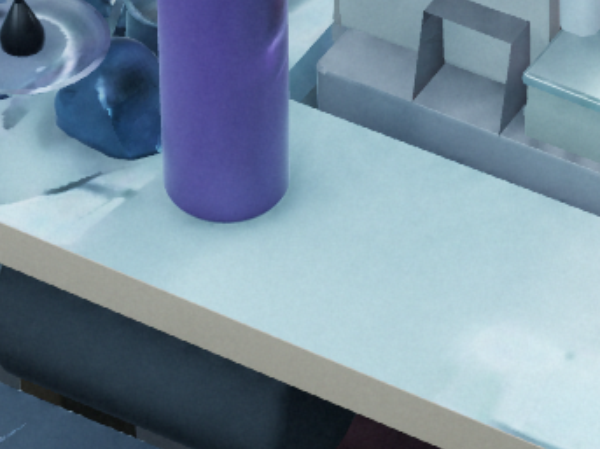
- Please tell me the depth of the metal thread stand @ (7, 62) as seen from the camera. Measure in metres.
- approximately 4.13 metres
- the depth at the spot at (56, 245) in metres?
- approximately 4.19 metres
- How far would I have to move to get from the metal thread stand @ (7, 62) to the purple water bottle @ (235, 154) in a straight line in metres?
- approximately 0.17 metres
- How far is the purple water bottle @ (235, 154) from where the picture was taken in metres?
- approximately 4.15 metres
